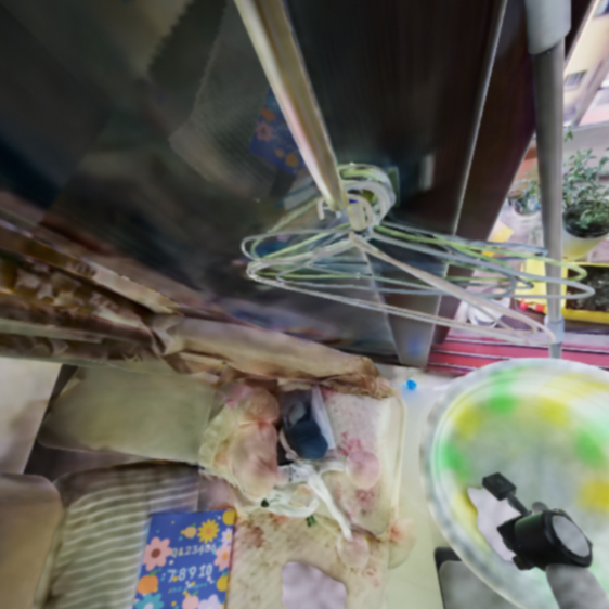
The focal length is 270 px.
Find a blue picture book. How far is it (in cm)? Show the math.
Location: (177, 582)
Endpoints: (139, 574), (226, 583)
Size in pixels = sqrt((226 - 139)^2 + (583 - 574)^2) = 87 px
Real size: about 24.2 cm
Depth = focal length * real size / size in pixels = 270 * 24.2 / 87 = 75.1 cm
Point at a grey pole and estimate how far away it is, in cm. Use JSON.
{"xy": [539, 3], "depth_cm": 17.8}
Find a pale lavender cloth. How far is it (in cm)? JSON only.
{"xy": [321, 601], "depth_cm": 67.6}
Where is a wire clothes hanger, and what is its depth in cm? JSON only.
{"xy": [556, 262], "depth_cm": 29.1}
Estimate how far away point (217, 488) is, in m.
0.923
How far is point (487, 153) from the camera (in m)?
0.305
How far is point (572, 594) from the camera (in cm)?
33.2
